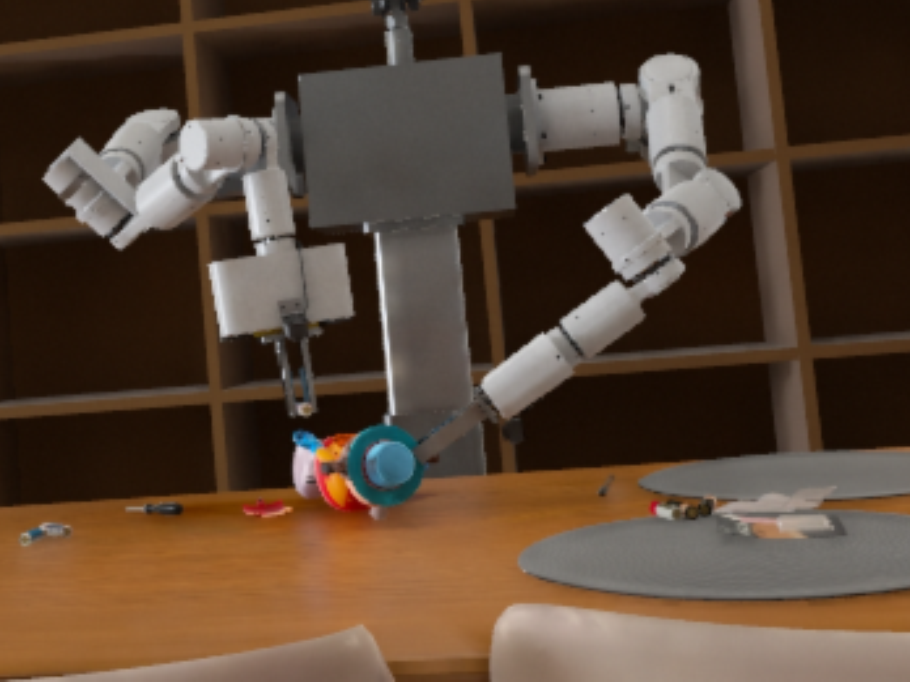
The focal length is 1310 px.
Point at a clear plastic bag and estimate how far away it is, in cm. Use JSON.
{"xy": [777, 503], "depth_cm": 128.9}
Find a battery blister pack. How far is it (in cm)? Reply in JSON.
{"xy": [783, 526], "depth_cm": 117.4}
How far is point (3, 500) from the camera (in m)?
3.097
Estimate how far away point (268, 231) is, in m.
1.546
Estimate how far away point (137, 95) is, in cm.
322.6
